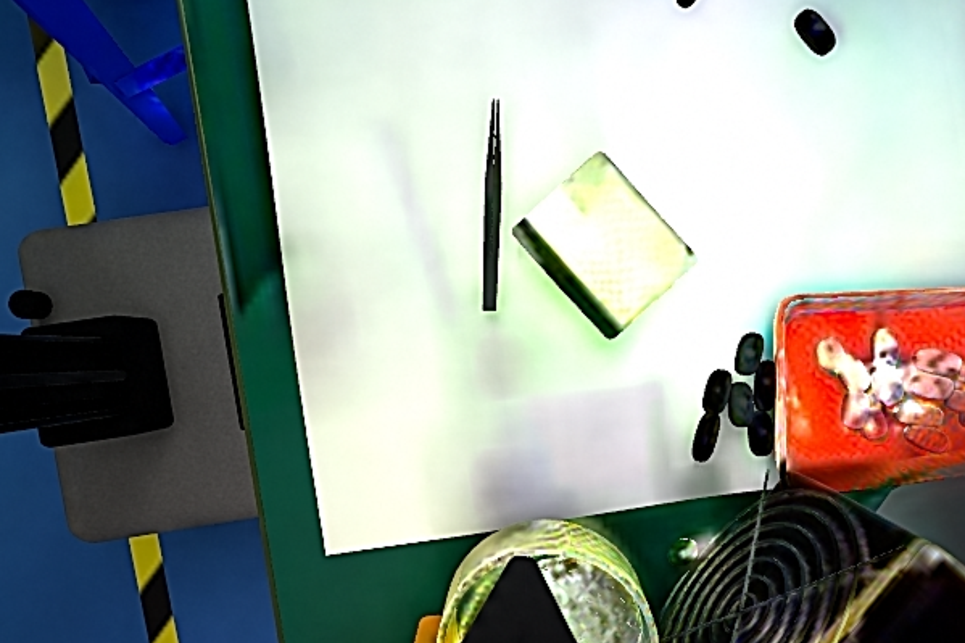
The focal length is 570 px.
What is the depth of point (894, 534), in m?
0.182
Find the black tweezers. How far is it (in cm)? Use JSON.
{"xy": [490, 195], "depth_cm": 25.2}
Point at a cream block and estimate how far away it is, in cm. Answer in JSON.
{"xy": [622, 260], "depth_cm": 24.4}
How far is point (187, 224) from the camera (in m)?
0.824
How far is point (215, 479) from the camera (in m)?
0.836
